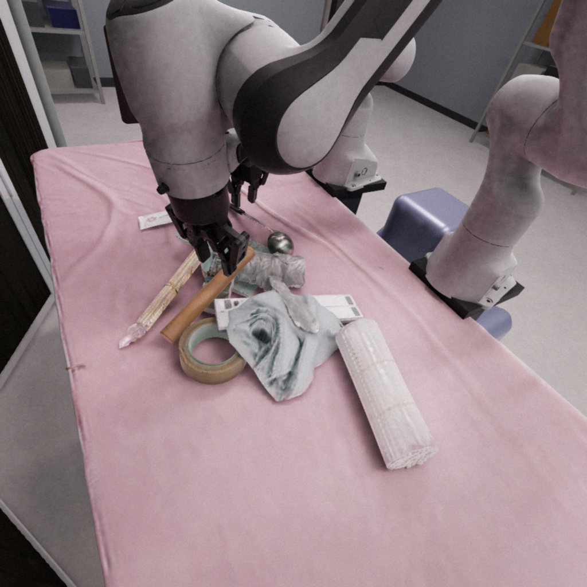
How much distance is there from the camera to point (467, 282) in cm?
68.9

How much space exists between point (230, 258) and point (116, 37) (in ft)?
0.891

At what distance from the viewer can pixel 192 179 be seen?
365 millimetres

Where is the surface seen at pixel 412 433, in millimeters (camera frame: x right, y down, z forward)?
(156, 184, 440)

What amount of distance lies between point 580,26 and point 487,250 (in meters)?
0.335

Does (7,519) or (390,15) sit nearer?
(390,15)

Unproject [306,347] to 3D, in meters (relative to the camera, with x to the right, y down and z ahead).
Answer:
(0.022, 0.090, 0.563)

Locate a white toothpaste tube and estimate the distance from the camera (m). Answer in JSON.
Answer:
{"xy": [149, 223], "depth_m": 0.761}

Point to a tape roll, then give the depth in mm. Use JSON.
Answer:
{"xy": [210, 324], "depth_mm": 555}

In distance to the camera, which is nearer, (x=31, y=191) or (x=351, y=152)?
(x=351, y=152)

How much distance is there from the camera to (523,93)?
1.744 ft

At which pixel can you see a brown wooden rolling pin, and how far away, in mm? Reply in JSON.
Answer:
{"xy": [174, 328], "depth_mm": 523}

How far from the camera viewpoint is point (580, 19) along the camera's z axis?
0.404m

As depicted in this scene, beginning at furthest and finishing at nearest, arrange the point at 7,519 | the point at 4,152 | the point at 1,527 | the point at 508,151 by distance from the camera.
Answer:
1. the point at 4,152
2. the point at 7,519
3. the point at 1,527
4. the point at 508,151

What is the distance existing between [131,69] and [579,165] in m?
0.565

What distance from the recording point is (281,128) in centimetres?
27.1

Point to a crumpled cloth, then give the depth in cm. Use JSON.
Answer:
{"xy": [273, 345], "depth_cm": 53.4}

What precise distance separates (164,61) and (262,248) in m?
0.487

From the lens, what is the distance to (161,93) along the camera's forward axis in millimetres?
291

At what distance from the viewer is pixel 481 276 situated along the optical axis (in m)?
0.672

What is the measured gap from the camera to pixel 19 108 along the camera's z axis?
1379 mm
